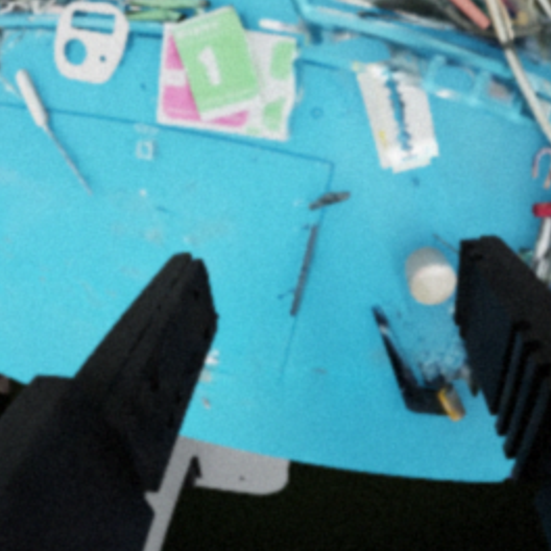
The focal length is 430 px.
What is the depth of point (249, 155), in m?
0.15
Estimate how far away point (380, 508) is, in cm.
145.9
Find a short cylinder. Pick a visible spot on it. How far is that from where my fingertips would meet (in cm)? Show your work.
Where the fingertips would meet: pixel (337, 287), depth ≈ 7.3 cm
Short cylinder: pixel (426, 261), depth ≈ 15.5 cm
Ahead = object depth - fingertip depth = 15.5 - 7.3 = 8.2 cm
Right of the fingertips ≈ 3.7 cm
Down from the fingertips ≈ -0.5 cm
Straight-line distance = √(ahead² + right² + down²) = √(8.2² + 3.7² + (-0.5)²) = 9.0 cm
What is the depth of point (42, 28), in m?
0.13
